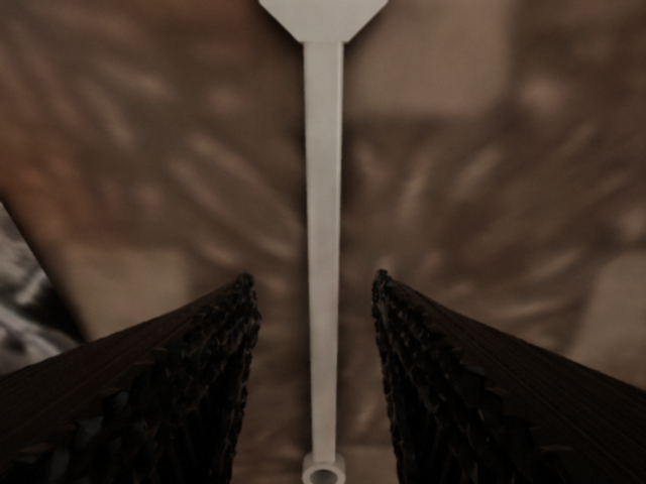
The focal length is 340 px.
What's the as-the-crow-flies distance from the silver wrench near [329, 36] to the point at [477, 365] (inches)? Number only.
3.1
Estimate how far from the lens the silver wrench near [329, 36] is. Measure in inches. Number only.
3.2
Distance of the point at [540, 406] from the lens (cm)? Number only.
3.3
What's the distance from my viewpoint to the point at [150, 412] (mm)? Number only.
42
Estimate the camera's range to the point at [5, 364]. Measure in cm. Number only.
13.4
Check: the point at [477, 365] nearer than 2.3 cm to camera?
no
